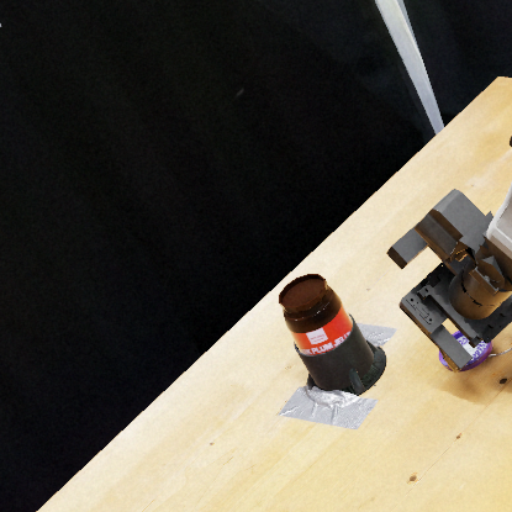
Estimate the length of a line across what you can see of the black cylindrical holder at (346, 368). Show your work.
Real size ≈ 9.4 cm
Opposite edges: (302, 362), (379, 378)
Apparent size = √((379 − 302)² + (378 − 362)²) = 79 px
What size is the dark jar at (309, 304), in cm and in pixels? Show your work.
Real size ≈ 9.6 cm
Opposite edges: (296, 277), (332, 349)
Apparent size = √((332 − 296)² + (349 − 277)²) = 80 px
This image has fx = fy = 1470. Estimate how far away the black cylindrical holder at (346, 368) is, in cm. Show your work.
Distance = focal length × real size / apparent size = 1470 × 9.4 / 79 = 174.9 cm
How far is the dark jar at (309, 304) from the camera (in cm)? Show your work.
Distance = focal length × real size / apparent size = 1470 × 9.6 / 80 = 176.4 cm
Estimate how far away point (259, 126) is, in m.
2.249
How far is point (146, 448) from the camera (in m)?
1.817
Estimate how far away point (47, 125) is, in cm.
193.0
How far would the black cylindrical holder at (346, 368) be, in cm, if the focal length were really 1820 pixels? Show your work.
Distance = focal length × real size / apparent size = 1820 × 9.4 / 79 = 216.6 cm
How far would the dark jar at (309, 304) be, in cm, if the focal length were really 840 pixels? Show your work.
Distance = focal length × real size / apparent size = 840 × 9.6 / 80 = 100.8 cm
